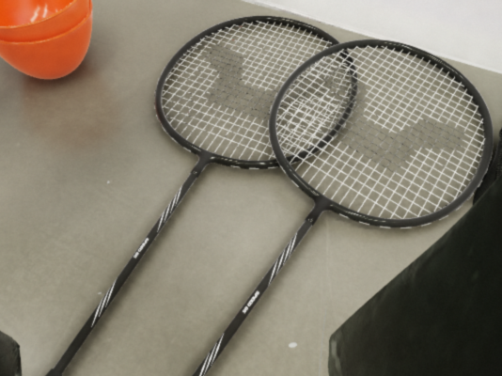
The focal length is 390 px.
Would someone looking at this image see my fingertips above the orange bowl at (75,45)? No.
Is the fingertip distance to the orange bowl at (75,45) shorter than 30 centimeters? No
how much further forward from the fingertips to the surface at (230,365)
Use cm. Around 15.2 centimeters forward.
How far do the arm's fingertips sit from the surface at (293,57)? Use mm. approx 432 millimeters
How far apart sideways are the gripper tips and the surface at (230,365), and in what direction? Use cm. Approximately 2.5 centimeters right.
